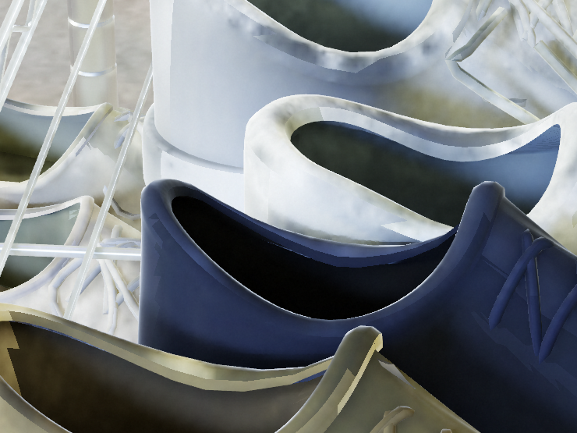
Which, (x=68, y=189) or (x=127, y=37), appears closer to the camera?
(x=68, y=189)

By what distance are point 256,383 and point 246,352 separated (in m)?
0.029

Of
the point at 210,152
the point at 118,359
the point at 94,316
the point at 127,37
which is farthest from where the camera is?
the point at 127,37

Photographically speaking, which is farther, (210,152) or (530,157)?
(210,152)

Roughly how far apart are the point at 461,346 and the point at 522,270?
0.029 meters

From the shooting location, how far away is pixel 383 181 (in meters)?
1.019

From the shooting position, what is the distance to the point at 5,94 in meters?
1.241

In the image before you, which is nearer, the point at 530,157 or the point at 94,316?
the point at 530,157

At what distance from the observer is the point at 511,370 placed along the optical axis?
896 mm

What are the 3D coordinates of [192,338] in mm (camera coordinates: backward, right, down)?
(-916, -29, 37)

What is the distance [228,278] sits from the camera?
90.9 centimetres

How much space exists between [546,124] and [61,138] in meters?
0.444

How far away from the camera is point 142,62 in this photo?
1.538 meters

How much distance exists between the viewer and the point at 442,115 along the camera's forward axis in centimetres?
106.3

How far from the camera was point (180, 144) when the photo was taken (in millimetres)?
1094

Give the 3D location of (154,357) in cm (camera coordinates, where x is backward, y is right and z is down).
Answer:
(-89.0, -3.9, 4.1)

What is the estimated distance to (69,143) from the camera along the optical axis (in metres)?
1.387

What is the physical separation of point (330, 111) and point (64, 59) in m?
0.569

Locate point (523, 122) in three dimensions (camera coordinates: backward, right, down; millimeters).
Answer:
(-1040, 80, -32)

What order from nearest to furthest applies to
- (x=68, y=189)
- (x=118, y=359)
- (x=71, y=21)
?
(x=118, y=359) < (x=68, y=189) < (x=71, y=21)

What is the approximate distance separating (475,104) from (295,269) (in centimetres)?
14.0

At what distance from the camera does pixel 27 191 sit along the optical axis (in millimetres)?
1128

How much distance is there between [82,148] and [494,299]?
1.427ft
